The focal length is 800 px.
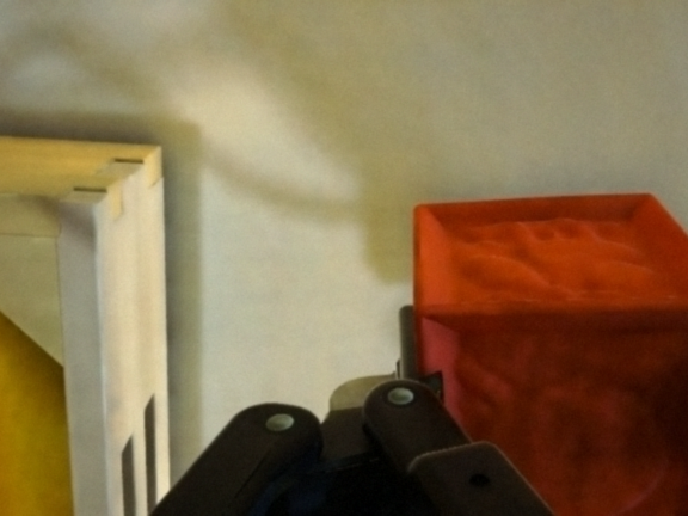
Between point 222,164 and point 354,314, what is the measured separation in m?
0.055

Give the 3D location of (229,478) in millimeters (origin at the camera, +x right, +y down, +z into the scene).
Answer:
(-15, 29, 106)

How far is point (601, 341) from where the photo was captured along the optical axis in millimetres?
133

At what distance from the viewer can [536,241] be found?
0.160 meters

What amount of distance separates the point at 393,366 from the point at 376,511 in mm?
110

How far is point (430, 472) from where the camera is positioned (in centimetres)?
9.8

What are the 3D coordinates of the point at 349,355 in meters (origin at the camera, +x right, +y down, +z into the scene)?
(0.002, 0.028, 0.231)

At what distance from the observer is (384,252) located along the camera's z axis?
0.220m

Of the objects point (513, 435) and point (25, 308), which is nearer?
point (513, 435)

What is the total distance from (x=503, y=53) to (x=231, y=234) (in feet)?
0.285

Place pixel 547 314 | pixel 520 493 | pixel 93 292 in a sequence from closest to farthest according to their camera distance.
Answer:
pixel 520 493
pixel 547 314
pixel 93 292

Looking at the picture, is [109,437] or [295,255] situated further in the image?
[295,255]

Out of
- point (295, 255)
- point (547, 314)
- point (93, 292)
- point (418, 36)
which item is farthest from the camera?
point (295, 255)

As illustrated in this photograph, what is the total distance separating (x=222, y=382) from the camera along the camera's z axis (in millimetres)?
235

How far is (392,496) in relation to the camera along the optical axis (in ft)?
0.401

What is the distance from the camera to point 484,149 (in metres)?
0.210

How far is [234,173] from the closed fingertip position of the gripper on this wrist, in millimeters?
93

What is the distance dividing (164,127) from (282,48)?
0.123 feet

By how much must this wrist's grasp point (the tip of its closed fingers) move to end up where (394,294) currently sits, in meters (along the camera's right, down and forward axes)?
(-0.028, -0.009, 0.054)

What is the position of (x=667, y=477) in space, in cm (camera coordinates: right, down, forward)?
(5.8, 4.0, 14.2)

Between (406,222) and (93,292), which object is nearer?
(93,292)

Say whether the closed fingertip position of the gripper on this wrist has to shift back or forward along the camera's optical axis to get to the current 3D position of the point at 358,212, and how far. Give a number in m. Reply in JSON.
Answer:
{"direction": "forward", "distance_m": 0.046}

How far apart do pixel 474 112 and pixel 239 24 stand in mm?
64

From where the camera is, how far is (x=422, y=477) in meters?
0.099

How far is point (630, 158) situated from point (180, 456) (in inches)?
6.15

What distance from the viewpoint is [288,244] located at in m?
0.220

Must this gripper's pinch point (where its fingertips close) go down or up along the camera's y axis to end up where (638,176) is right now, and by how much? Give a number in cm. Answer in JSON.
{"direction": "up", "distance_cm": 4.1}
